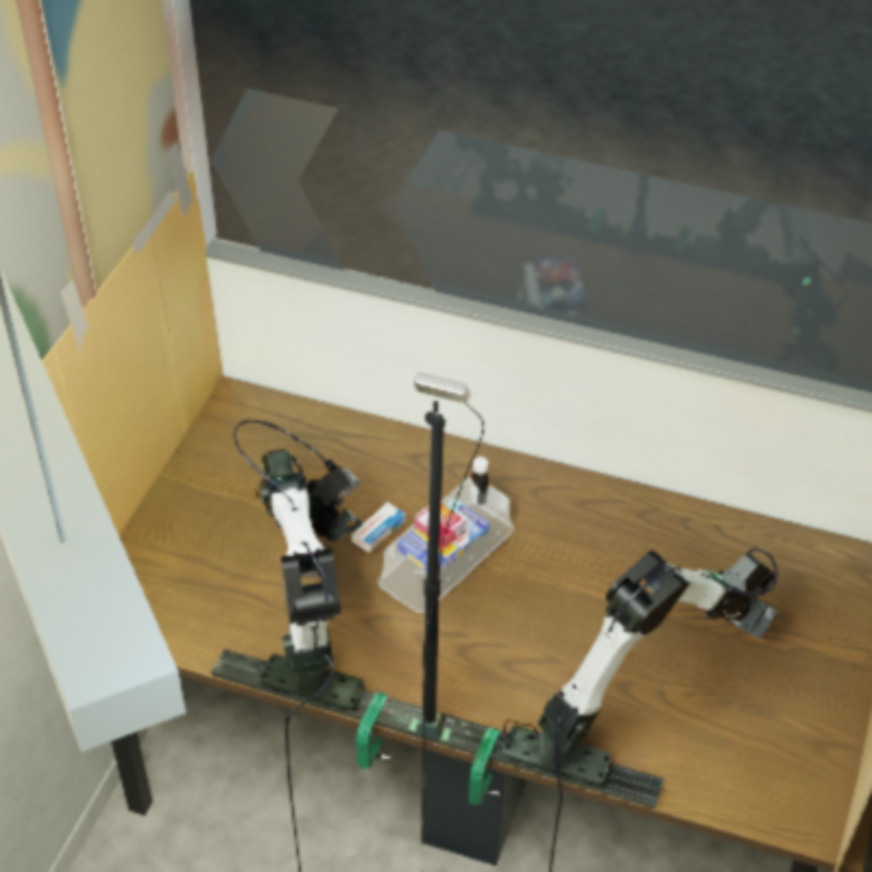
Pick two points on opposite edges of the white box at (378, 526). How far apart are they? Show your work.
True size: about 12.2 cm
Edges: (357, 544), (398, 510)
Size in the image = sqrt((398 - 357)^2 + (544 - 510)^2) = 53 px
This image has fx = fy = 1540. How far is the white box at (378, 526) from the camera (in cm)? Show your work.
Distance from the camera = focal length * true size / size in the image = 1540 * 12.2 / 53 = 354.5 cm
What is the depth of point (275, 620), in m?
3.17
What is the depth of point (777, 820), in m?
2.88
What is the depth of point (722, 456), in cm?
333.4
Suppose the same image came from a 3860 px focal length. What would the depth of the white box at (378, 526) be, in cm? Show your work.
Distance from the camera = focal length * true size / size in the image = 3860 * 12.2 / 53 = 888.5 cm
